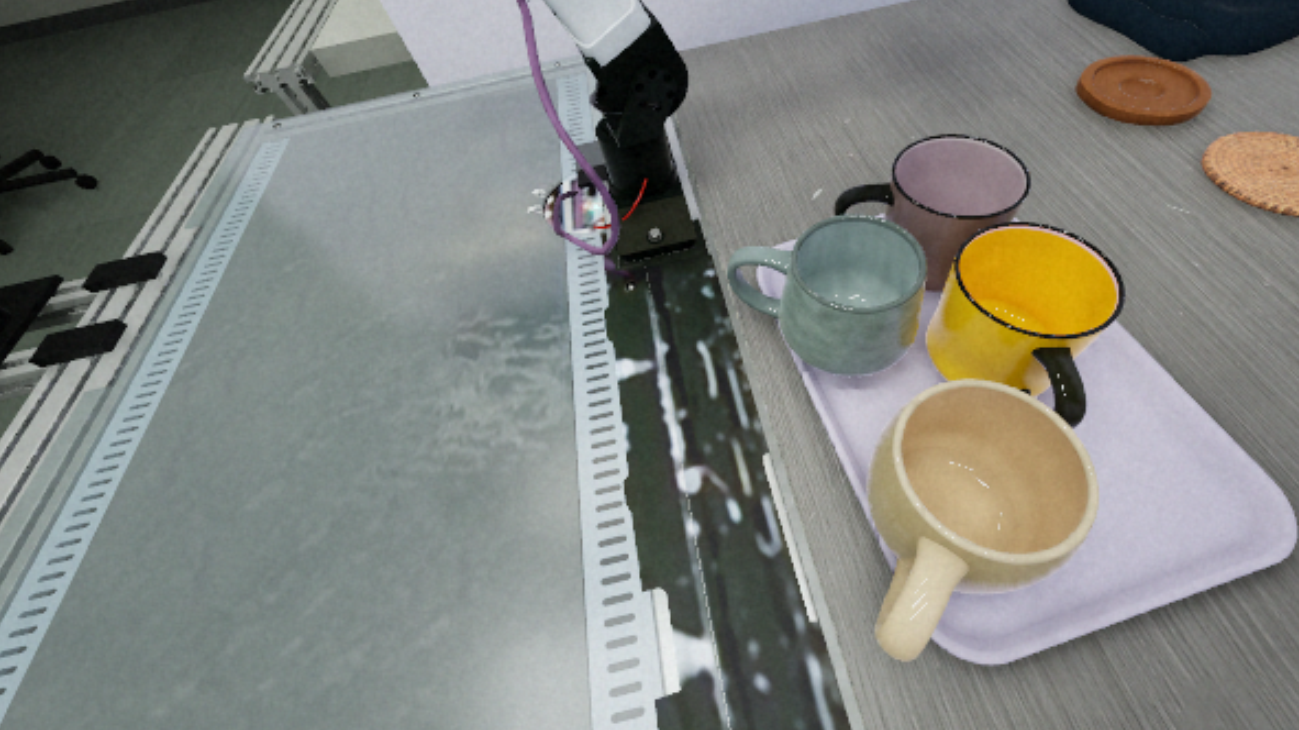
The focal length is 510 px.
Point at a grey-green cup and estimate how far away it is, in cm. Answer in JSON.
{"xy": [829, 311], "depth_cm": 29.5}
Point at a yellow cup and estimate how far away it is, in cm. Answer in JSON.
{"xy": [1014, 271], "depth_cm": 34.1}
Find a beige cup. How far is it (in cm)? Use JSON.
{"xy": [998, 489], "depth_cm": 29.5}
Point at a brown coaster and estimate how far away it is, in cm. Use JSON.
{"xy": [1111, 91], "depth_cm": 50.2}
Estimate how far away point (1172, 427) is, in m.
0.313
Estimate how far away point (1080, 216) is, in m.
0.423
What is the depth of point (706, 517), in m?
0.317
